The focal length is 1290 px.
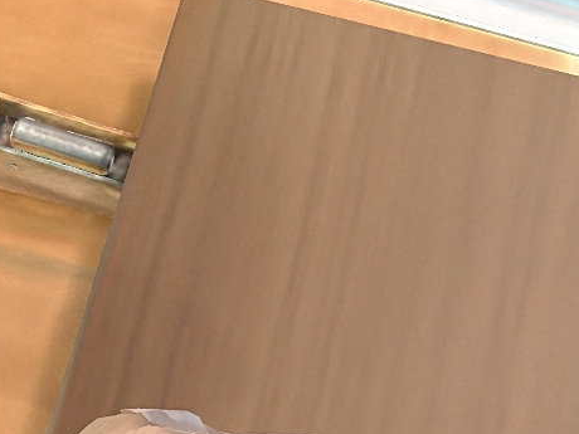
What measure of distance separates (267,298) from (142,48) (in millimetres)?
106

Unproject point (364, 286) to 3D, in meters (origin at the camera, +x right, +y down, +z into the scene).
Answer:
(0.019, 0.018, 0.334)

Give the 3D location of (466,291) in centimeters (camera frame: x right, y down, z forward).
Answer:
(4.6, 1.9, 33.6)

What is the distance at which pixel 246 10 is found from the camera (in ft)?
1.20

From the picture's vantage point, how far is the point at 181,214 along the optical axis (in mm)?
338

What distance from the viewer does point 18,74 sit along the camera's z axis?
0.39 m

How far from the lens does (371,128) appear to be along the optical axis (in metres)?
0.35

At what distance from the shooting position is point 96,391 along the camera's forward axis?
0.32 metres

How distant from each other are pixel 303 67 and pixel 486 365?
0.318ft

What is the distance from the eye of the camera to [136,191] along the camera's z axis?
1.116ft

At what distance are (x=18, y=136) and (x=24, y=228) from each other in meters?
0.03

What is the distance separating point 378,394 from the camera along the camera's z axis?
0.32 meters

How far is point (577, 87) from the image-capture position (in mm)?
364

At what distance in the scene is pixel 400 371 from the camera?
32.5 cm

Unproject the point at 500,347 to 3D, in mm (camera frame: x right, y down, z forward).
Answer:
(54, 34, 330)
